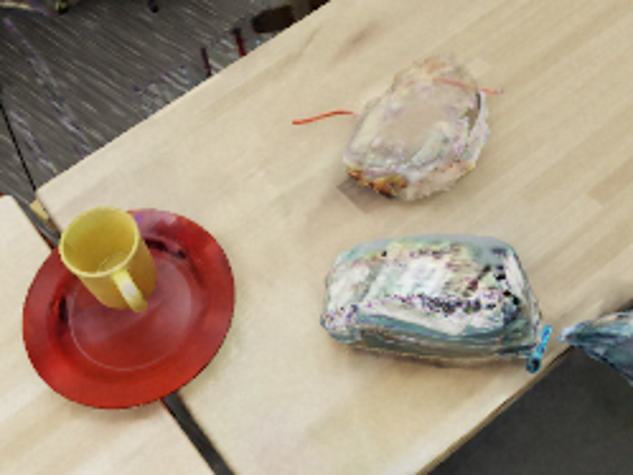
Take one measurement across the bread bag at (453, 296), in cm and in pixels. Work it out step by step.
Physical size ~ 21.6 cm
Edges: (325, 278), (538, 308)
Size in pixels = sqrt((538 - 325)**2 + (308 - 278)**2) = 215 px
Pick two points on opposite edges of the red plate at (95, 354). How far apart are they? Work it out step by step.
Physical size ~ 25.8 cm
Edges: (30, 360), (230, 264)
Size in pixels = sqrt((230 - 30)**2 + (360 - 264)**2) = 222 px
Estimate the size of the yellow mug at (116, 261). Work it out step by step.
Physical size ~ 12.6 cm
Edges: (76, 216), (149, 297)
Size in pixels = sqrt((149 - 76)**2 + (297 - 216)**2) = 109 px
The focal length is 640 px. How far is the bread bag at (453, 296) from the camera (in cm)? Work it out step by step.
Distance from the camera = focal length * physical size / size in pixels = 640 * 21.6 / 215 = 64.3 cm
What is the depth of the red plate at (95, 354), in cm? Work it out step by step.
Distance from the camera = focal length * physical size / size in pixels = 640 * 25.8 / 222 = 74.4 cm
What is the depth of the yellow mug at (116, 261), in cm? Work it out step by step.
Distance from the camera = focal length * physical size / size in pixels = 640 * 12.6 / 109 = 74.0 cm
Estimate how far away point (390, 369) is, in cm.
71.2
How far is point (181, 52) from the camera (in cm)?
229.5
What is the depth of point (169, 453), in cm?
70.3
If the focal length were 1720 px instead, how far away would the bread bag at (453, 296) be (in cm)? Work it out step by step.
Distance from the camera = focal length * physical size / size in pixels = 1720 * 21.6 / 215 = 172.8 cm
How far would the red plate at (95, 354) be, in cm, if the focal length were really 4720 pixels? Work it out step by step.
Distance from the camera = focal length * physical size / size in pixels = 4720 * 25.8 / 222 = 548.5 cm
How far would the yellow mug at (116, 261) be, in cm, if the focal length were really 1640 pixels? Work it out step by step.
Distance from the camera = focal length * physical size / size in pixels = 1640 * 12.6 / 109 = 189.6 cm
